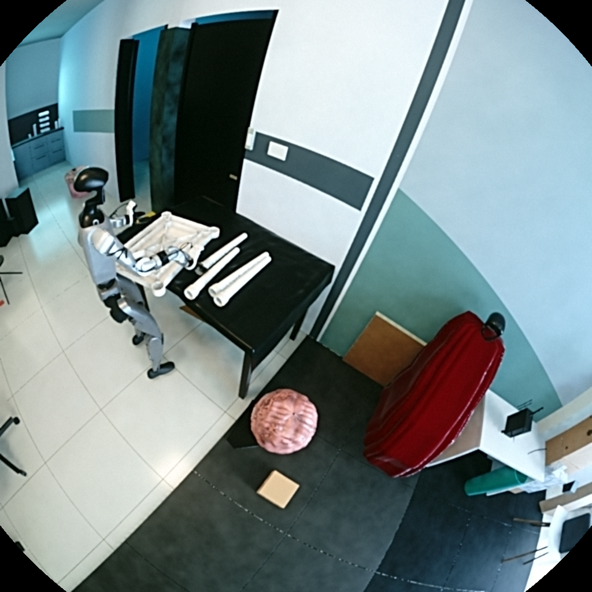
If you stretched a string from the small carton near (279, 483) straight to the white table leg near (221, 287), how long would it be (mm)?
Looks like 1075 millimetres.

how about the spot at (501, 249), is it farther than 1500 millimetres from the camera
No

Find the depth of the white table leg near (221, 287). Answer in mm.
1104 millimetres, roughly.

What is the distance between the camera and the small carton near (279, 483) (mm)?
Its depth is about 1132 millimetres.

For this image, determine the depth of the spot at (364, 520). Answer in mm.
1117 millimetres, roughly.

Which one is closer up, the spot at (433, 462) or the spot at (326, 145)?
It's the spot at (326, 145).

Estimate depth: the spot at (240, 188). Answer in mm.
Estimated at 1616 millimetres.

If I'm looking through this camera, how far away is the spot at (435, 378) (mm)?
Close to 1112 millimetres.

